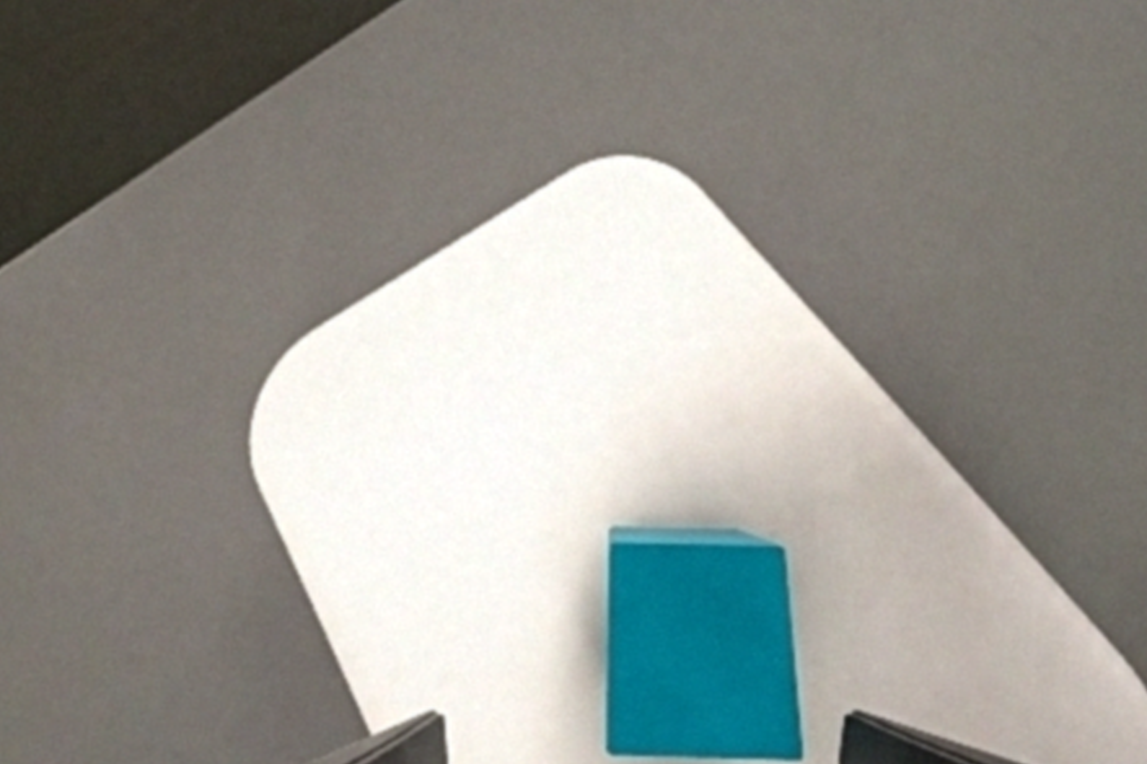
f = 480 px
Q1. Edge to edge, how wide is the blue cube at pixel (664, 584)? (Unit: cm)
A1. 3.9

